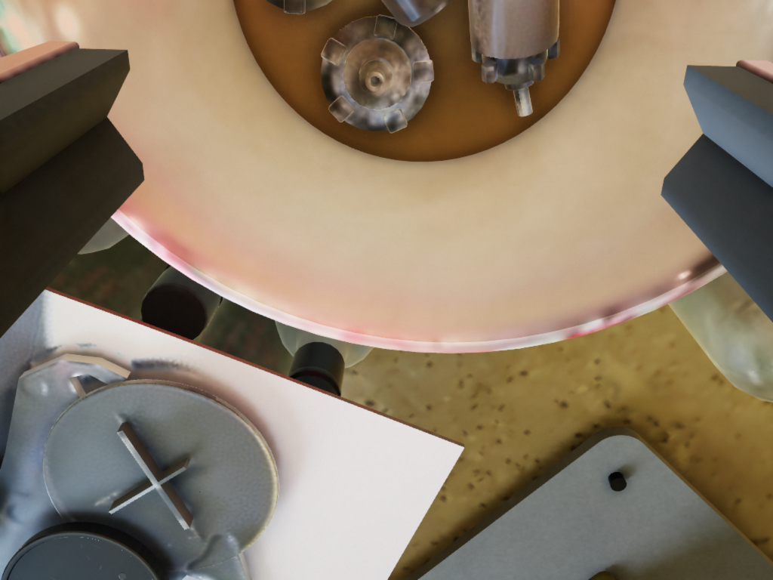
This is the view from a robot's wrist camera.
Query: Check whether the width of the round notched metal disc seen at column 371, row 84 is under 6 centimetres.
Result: Yes
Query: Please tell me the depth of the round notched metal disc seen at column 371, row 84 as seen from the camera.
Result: 23.8 centimetres
